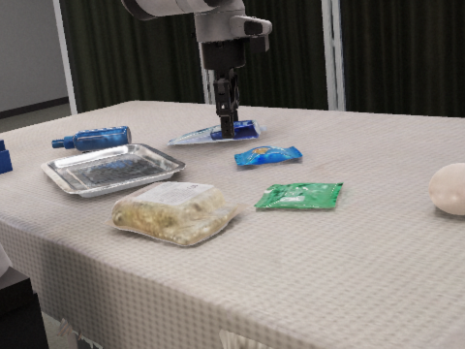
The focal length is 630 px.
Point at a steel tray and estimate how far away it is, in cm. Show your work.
Pixel: (119, 173)
Edges: (54, 182), (172, 157)
Span in the image = sqrt((172 - 54)^2 + (182 - 157)^2) = 121 px
True span: about 19.1 cm
Distance from the camera = focal length * true span / span in the image = 630 * 19.1 / 121 = 99.4 cm
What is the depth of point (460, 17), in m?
1.39
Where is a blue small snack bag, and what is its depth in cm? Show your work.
Pixel: (266, 157)
Edges: (234, 157), (300, 151)
Span in the image = sqrt((300 - 234)^2 + (157 - 151)^2) = 66 px
True span: about 10.2 cm
Distance from the camera = focal length * true span / span in the image = 630 * 10.2 / 66 = 97.4 cm
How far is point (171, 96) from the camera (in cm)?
204.4
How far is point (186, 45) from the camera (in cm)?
200.5
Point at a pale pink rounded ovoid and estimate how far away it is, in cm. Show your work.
Pixel: (449, 182)
Edges: (460, 162), (460, 214)
Span in the image = 214 - 162 = 52 px
True span: about 5.5 cm
Distance from the camera = focal length * true span / span in the image = 630 * 5.5 / 52 = 66.6 cm
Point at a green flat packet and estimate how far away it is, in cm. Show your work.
Pixel: (296, 199)
Edges: (262, 195), (338, 195)
Span in the image = 338 - 262 = 76 px
True span: about 9.6 cm
Distance from the camera = focal length * true span / span in the image = 630 * 9.6 / 76 = 79.6 cm
